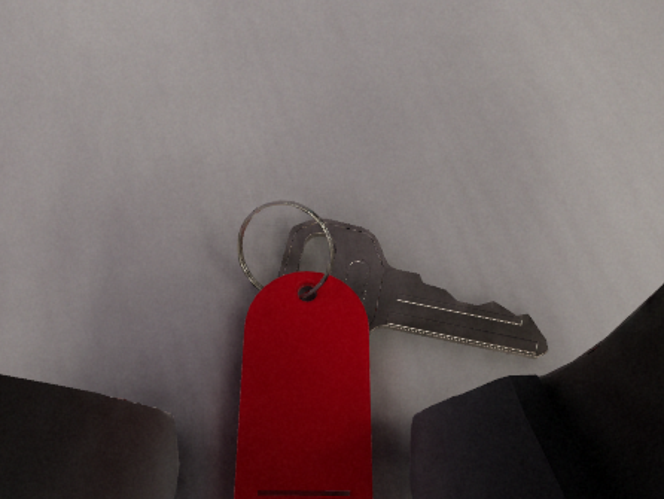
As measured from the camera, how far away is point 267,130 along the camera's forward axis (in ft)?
0.472

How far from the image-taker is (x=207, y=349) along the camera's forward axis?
0.412 feet

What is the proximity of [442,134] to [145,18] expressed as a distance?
0.072 metres

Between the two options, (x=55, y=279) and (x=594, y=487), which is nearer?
(x=594, y=487)

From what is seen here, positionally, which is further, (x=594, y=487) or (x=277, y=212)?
(x=277, y=212)

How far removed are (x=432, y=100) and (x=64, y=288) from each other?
0.270ft

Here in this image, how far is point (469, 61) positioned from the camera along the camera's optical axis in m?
0.151

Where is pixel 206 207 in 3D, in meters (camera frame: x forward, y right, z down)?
(0.137, -0.025, -0.008)

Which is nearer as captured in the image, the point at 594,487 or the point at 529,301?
the point at 594,487

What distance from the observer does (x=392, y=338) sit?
0.126 meters

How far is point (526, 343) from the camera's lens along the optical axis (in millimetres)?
123

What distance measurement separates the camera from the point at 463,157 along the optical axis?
5.56 inches

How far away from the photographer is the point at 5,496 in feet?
0.181

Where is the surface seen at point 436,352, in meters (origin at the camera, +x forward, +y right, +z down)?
(0.125, 0.019, 0.018)

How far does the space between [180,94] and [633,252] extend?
3.79 inches

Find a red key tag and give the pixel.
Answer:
(288, 447)

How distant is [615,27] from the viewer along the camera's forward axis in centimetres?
15.4
